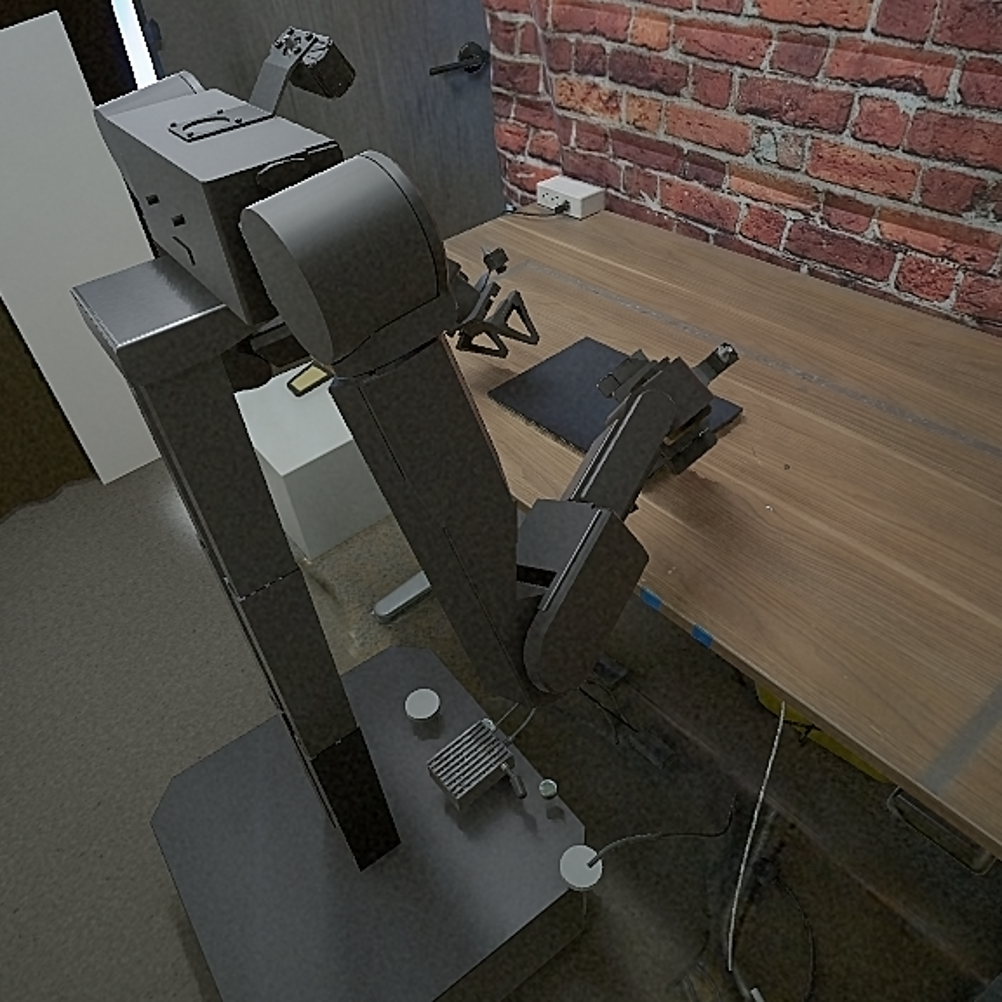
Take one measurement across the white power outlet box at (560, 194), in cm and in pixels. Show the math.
Actual size ≈ 16.1 cm
Edges: (535, 186), (605, 208)
Apparent size = sqrt((605 - 535)^2 + (208 - 186)^2) = 73 px
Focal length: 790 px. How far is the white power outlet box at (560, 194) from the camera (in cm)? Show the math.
Depth = focal length * actual size / apparent size = 790 * 16.1 / 73 = 174.2 cm
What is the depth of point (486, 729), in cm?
136.0
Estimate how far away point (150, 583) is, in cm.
222.3
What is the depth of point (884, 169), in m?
1.194
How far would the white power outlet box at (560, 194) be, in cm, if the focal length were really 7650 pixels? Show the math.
Depth = focal length * actual size / apparent size = 7650 * 16.1 / 73 = 1687.2 cm
